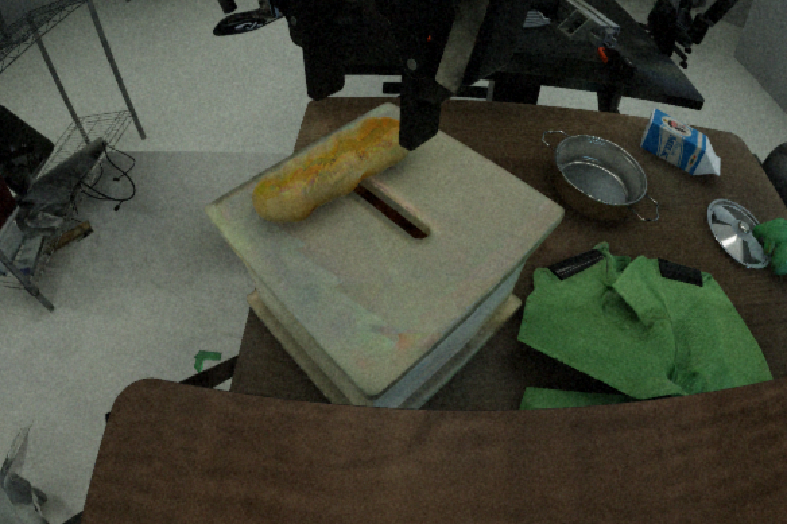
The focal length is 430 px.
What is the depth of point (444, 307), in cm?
18.9
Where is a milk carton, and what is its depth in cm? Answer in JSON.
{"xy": [659, 142], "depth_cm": 38.6}
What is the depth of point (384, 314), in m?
0.190
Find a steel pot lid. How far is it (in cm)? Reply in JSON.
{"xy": [744, 240], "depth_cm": 30.2}
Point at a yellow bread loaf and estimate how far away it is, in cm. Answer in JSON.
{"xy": [295, 190], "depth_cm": 21.9}
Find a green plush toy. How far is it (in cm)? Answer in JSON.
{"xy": [779, 228], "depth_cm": 27.6}
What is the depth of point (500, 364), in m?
0.276
